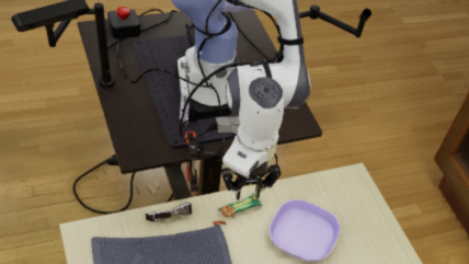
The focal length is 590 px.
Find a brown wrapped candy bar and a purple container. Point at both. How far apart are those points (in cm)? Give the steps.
Brown wrapped candy bar: at (160, 216), depth: about 156.9 cm
Purple container: at (309, 220), depth: about 165.9 cm
Gap in the image plane: about 40.3 cm
Depth gap = 165.9 - 156.9 = 9.0 cm
Distance = sqrt(gap in the image plane^2 + depth gap^2) = sqrt(40.3^2 + 9.0^2) = 41.3 cm
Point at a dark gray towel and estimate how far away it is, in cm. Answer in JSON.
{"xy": [205, 254], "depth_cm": 154.1}
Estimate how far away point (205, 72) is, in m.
1.61
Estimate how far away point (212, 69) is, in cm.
159.2
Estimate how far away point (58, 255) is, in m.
2.27
